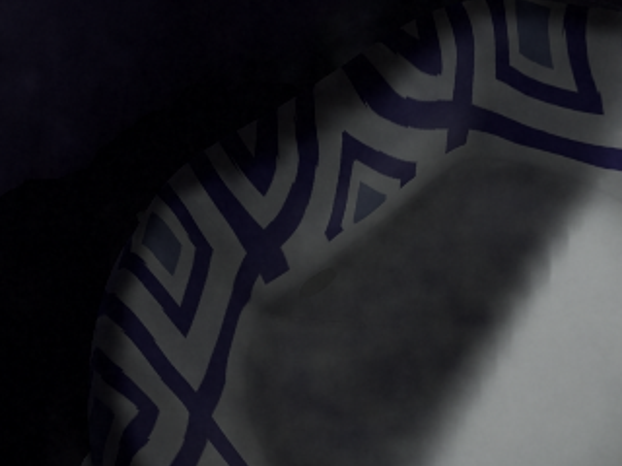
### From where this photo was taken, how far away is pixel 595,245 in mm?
144

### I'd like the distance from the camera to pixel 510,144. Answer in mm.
163

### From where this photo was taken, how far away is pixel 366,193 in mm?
162

